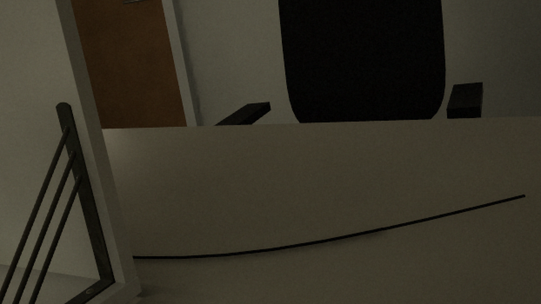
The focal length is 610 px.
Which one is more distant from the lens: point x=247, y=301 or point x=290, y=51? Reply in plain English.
Point x=290, y=51, I'd say.
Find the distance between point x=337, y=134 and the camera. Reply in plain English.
Close to 111.3 cm.
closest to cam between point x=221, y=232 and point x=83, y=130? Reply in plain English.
Should be point x=83, y=130.
